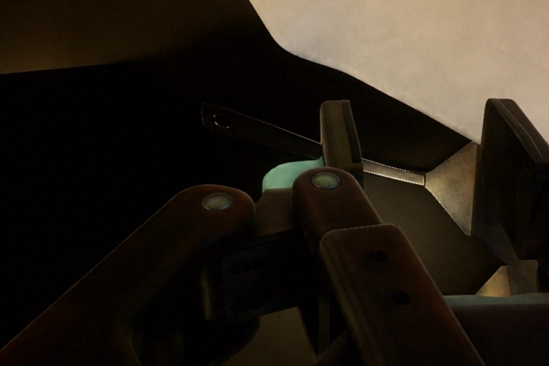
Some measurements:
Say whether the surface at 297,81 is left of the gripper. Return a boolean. True
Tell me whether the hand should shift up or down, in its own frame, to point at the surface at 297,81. You'd move down.
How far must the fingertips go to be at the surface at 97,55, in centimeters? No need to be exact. About 37 centimetres.
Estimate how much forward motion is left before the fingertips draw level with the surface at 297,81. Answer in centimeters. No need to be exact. Close to 21 centimetres.
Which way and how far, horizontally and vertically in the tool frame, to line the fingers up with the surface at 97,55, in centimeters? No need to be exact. Move the gripper 16 centimetres to the left and 9 centimetres down.
